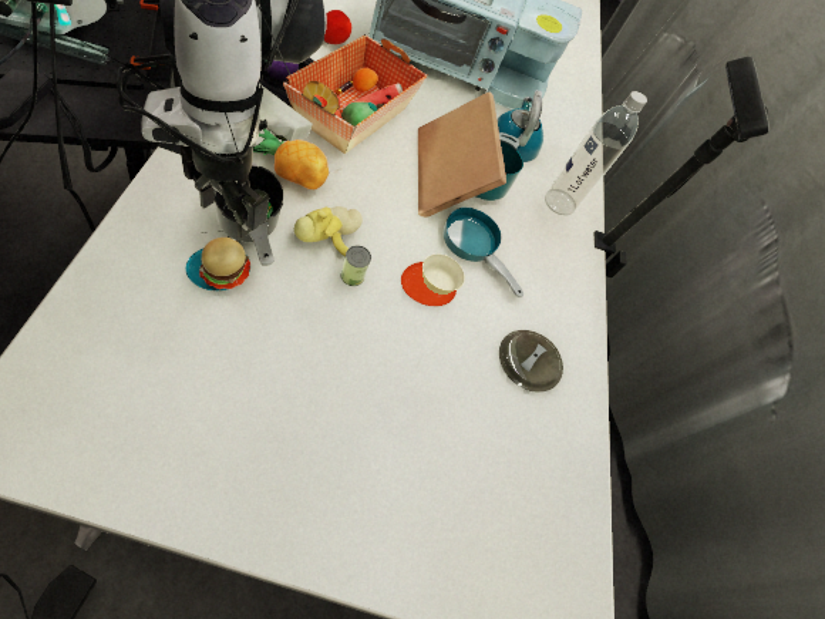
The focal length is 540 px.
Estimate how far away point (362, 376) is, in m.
0.84
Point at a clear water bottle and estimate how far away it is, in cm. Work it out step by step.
Position in the image: (582, 175)
Edge pixels: (550, 210), (630, 109)
Apparent size = sqrt((630 - 550)**2 + (210 - 109)**2) = 129 px
Actual size ~ 26.5 cm
Depth = focal length * actual size / apparent size = 540 * 26.5 / 129 = 110.9 cm
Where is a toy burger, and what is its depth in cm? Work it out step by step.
Position in the image: (219, 263)
Edge pixels: (224, 237), (224, 288)
Apparent size = 288 - 237 = 51 px
Actual size ~ 8.2 cm
Depth = focal length * actual size / apparent size = 540 * 8.2 / 51 = 86.8 cm
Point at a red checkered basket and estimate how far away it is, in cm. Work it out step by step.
Position in the image: (363, 54)
Edge pixels: (330, 52), (384, 124)
Apparent size = sqrt((384 - 330)**2 + (124 - 52)**2) = 90 px
Actual size ~ 18.8 cm
Depth = focal length * actual size / apparent size = 540 * 18.8 / 90 = 112.8 cm
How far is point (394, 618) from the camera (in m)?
0.67
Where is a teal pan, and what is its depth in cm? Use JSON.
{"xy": [464, 231], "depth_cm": 106.1}
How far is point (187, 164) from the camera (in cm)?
73.4
